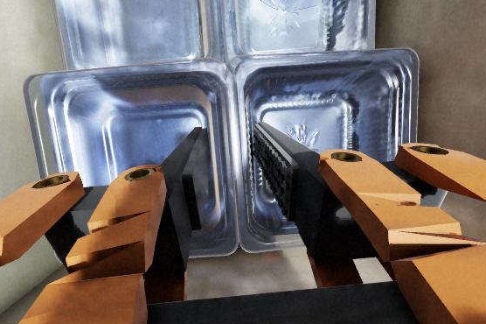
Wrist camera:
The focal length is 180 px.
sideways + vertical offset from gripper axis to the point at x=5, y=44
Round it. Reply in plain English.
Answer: The alignment correction needed for the point at x=5, y=44 in the gripper's own frame is 12 centimeters left and 5 centimeters up.
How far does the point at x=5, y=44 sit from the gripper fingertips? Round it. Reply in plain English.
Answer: The Euclidean distance from the gripper fingertips to the point at x=5, y=44 is 13 centimeters.
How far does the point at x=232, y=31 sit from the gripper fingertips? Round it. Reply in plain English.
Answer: The Euclidean distance from the gripper fingertips to the point at x=232, y=31 is 8 centimeters.
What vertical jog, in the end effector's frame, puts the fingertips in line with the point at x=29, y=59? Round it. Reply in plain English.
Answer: For the arm to point straight at the point at x=29, y=59, its up/down shift in the gripper's own frame is 5 centimeters up.
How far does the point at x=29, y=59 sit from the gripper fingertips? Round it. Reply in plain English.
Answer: The Euclidean distance from the gripper fingertips to the point at x=29, y=59 is 13 centimeters.
